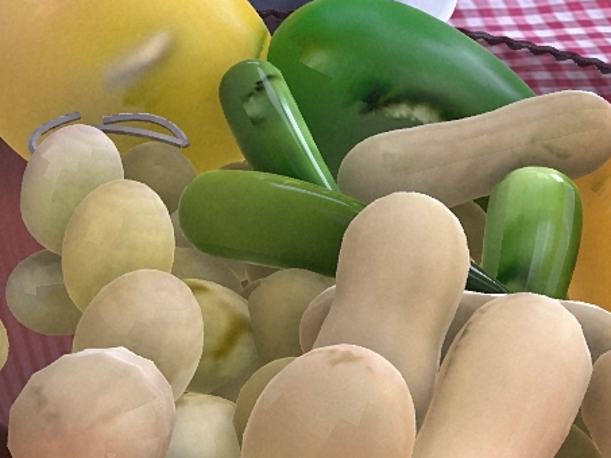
the pale roundish food at <73, 412> depth estimate = 96 mm
the point at <573, 384> vs the pepper at <258, 218> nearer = The point at <573, 384>
depth order the point at <429, 367> vs the point at <510, 109> - farther = The point at <510, 109>
depth at the point at <223, 90> = 177 mm
the point at <177, 8> depth (from camera) = 180 mm
camera range to the point at <337, 27> = 181 mm
range to the point at <439, 134> = 162 mm
